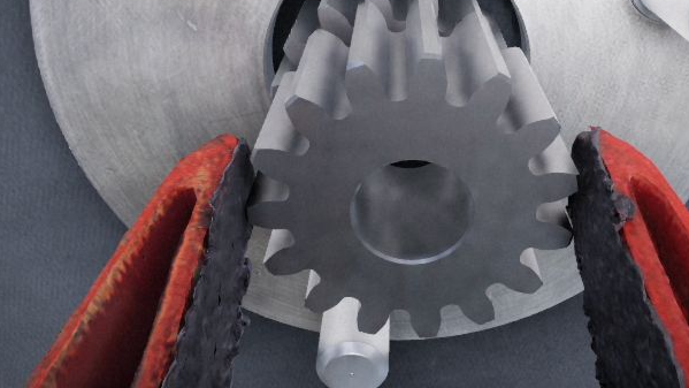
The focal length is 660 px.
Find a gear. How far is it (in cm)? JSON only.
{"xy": [383, 77], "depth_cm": 7.8}
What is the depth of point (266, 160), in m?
0.080
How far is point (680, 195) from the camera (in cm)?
14.0
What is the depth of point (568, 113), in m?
0.131
